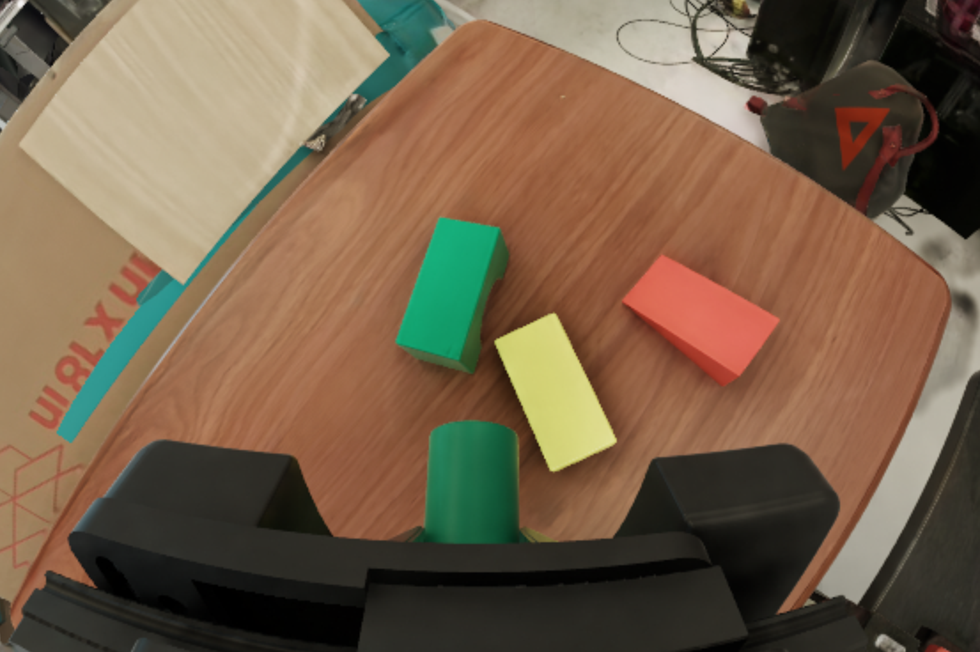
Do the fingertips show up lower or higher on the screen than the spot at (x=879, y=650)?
higher

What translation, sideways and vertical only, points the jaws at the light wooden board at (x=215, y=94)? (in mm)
165 mm to the left and 135 mm up

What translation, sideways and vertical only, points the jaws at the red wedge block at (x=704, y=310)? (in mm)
97 mm to the right and 45 mm up

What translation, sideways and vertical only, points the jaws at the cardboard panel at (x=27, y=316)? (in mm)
299 mm to the left and 12 mm up

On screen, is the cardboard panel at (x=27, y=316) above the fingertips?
yes

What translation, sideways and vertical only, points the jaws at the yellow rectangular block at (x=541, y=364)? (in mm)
29 mm to the right and 22 mm up

